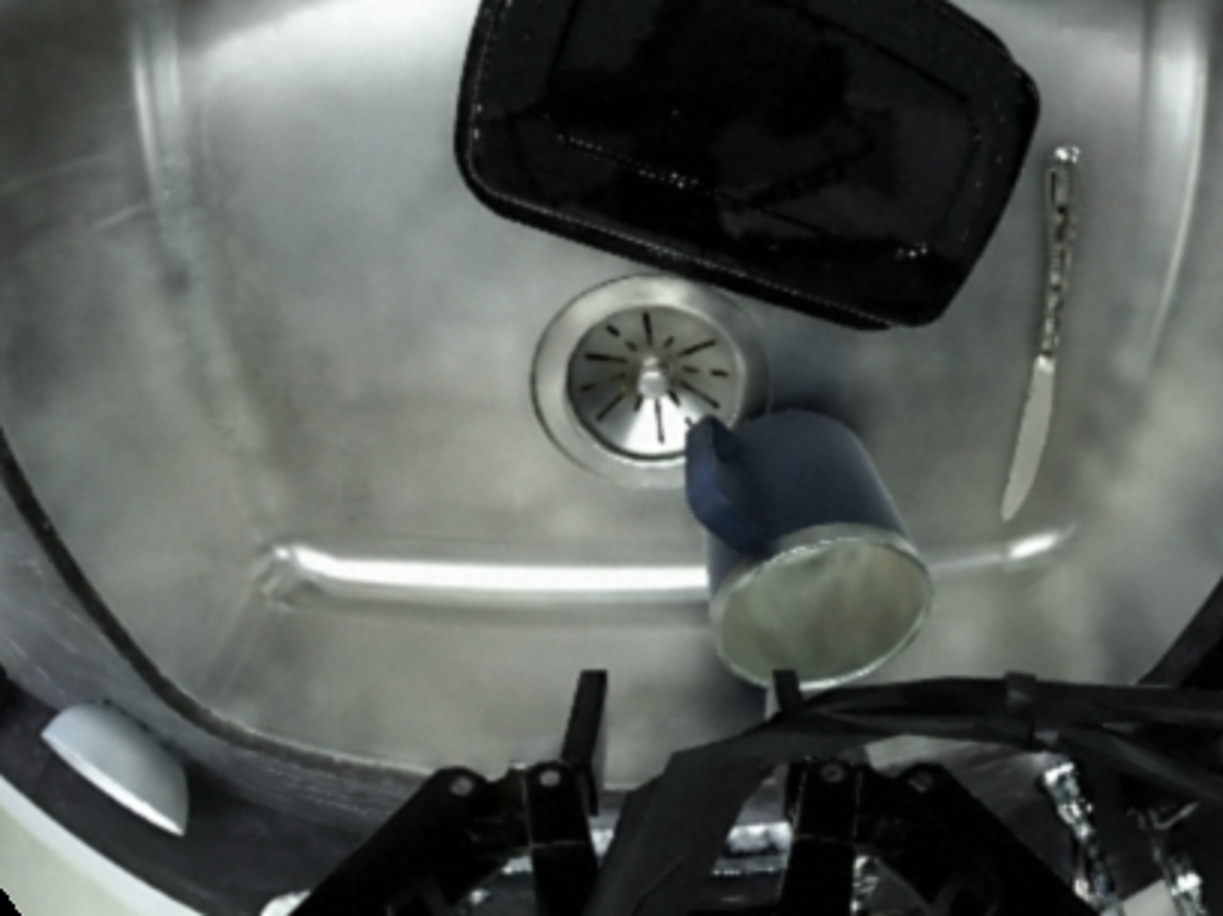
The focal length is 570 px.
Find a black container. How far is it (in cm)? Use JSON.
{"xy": [842, 160], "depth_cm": 16.4}
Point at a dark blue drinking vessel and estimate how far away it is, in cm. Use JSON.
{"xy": [815, 569], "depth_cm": 28.5}
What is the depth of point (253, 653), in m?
0.247
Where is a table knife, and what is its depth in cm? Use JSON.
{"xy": [1065, 178], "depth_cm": 19.9}
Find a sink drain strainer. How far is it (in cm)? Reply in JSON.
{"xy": [629, 388], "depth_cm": 29.2}
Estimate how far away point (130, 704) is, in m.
0.195
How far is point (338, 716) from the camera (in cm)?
23.4
